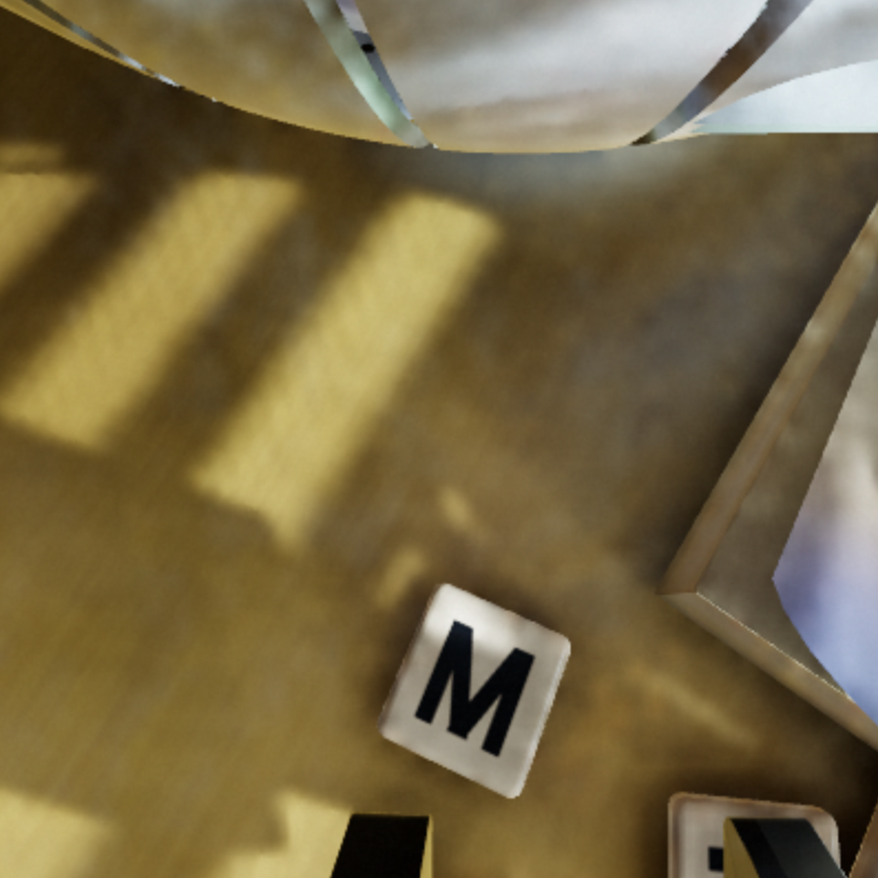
1. The small tile at pixel (494,684) is how far from the camera?
[a] 4.6 centimetres
[b] 8.2 centimetres
b
2. For a two-finger grasp, how wide is the small tile at pixel (494,684)?
1.9 centimetres
